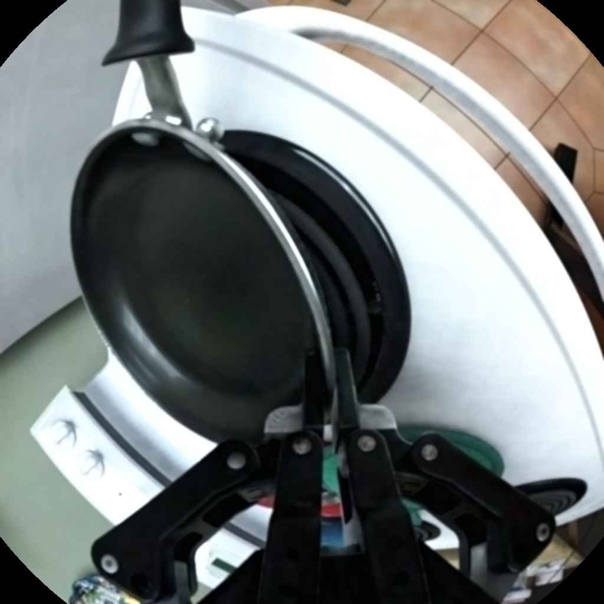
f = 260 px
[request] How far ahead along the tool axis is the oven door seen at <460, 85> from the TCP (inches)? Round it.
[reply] 3 inches
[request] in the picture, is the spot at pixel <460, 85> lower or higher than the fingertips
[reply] higher
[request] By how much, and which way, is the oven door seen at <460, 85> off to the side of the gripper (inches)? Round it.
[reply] right: 3 inches
